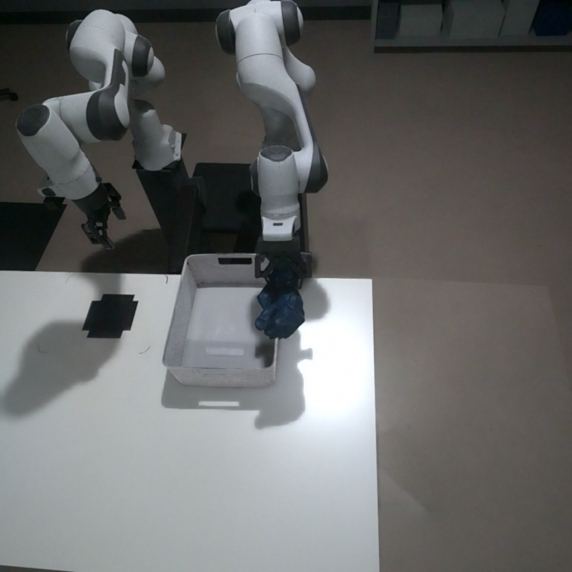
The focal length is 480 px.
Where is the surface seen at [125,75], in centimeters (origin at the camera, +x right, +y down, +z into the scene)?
(-35.4, -46.6, 105.2)

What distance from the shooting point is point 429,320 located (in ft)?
7.158

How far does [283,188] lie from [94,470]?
2.710 feet

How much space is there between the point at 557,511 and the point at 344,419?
1.091 m

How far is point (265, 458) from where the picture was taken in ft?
3.802

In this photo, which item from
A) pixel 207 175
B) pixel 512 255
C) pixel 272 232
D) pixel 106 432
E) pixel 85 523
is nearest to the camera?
pixel 272 232

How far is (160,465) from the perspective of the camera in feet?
3.831

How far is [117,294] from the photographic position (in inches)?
57.54

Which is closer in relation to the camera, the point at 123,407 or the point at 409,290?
the point at 123,407

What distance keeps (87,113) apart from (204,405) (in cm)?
74.3

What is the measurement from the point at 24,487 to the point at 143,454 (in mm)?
295

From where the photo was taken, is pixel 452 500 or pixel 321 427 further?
pixel 452 500

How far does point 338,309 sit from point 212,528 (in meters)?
0.650

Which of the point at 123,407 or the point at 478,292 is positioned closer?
the point at 123,407

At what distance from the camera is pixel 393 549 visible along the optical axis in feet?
5.541

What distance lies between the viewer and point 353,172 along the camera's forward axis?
107.94 inches

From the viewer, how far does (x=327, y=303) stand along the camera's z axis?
4.555ft

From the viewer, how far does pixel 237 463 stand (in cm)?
115.7

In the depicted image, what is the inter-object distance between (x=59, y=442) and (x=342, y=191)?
1.942m

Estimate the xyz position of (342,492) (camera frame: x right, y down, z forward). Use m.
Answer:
(0.130, 0.480, 1.103)

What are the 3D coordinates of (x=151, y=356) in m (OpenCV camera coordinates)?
(-0.379, 0.198, 1.335)

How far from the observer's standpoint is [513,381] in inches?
78.55

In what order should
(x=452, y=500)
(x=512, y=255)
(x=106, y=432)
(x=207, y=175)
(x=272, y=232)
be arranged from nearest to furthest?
(x=272, y=232) → (x=106, y=432) → (x=452, y=500) → (x=207, y=175) → (x=512, y=255)
